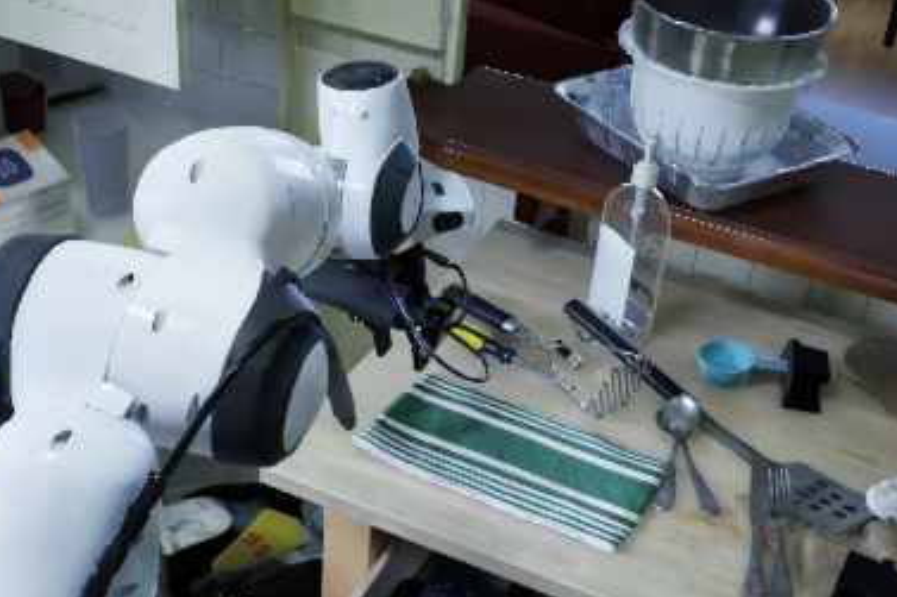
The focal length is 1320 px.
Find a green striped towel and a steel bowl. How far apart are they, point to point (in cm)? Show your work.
Green striped towel: at (467, 453), depth ~ 147.8 cm
Steel bowl: at (734, 17), depth ~ 176.0 cm
Difference in the image plane ~ 67.7 cm
Depth difference = 176.0 - 147.8 = 28.2 cm
Total distance = sqrt(difference in the image plane**2 + depth difference**2) = sqrt(67.7**2 + 28.2**2) = 73.3 cm
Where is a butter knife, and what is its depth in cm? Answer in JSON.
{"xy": [762, 488], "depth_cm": 146.0}
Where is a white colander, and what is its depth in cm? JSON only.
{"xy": [665, 101], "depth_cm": 163.7}
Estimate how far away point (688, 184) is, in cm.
162.0
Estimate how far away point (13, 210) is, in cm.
165.5
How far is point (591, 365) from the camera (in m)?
1.643
